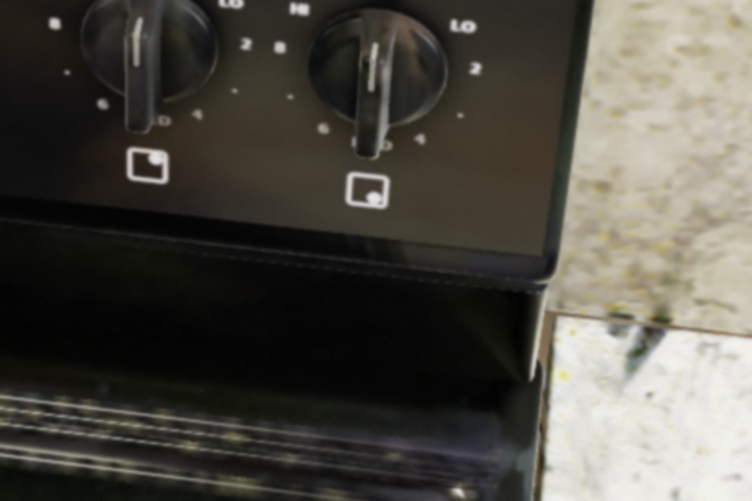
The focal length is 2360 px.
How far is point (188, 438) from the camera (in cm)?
90.2
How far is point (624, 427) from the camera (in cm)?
97.3
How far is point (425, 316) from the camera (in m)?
0.884
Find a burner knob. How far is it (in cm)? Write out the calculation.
Position in the image: (351, 64)
Opposite edges: (326, 106), (433, 36)
Size in pixels = sqrt((433 - 326)^2 + (106 - 36)^2) = 128 px
True size: about 4.2 cm
Depth = focal length * true size / size in pixels = 2360 * 4.2 / 128 = 77.4 cm
